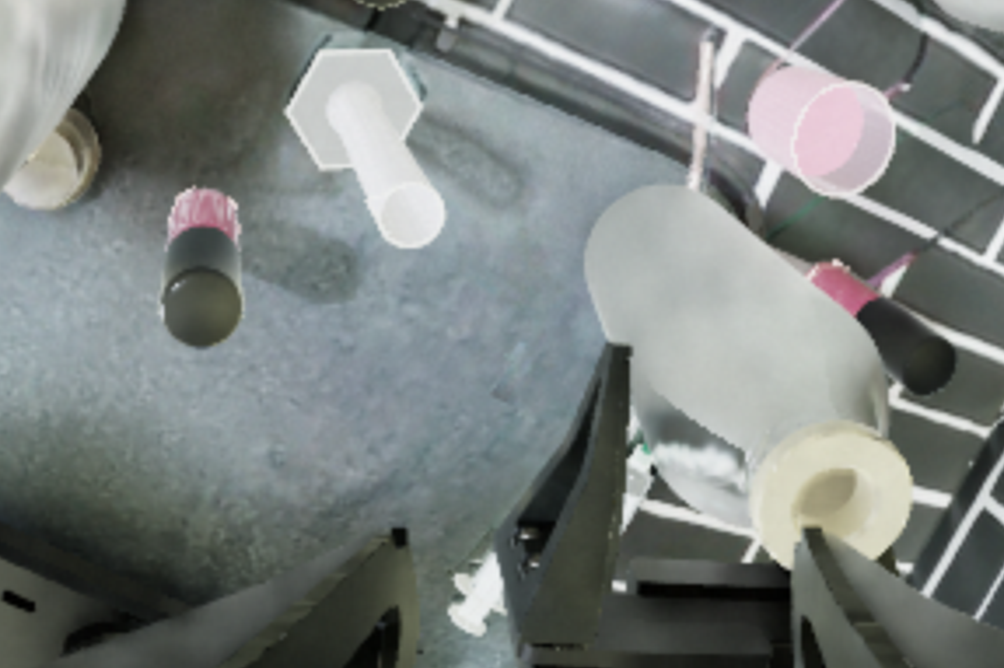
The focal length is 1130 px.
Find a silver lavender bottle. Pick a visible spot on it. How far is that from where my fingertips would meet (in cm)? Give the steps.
Where the fingertips would meet: at (603, 566), depth ≈ 15.3 cm
Silver lavender bottle: at (697, 375), depth ≈ 26.0 cm
Forward = object depth - fingertip depth = 26.0 - 15.3 = 10.7 cm
Right of the fingertips ≈ 1.5 cm
Down from the fingertips ≈ -2.6 cm
Distance = sqrt(forward^2 + right^2 + down^2) = sqrt(10.7^2 + 1.5^2 + (-2.6)^2) = 11.1 cm
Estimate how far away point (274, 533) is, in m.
0.439
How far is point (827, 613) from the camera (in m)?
0.119
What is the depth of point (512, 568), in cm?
31.2
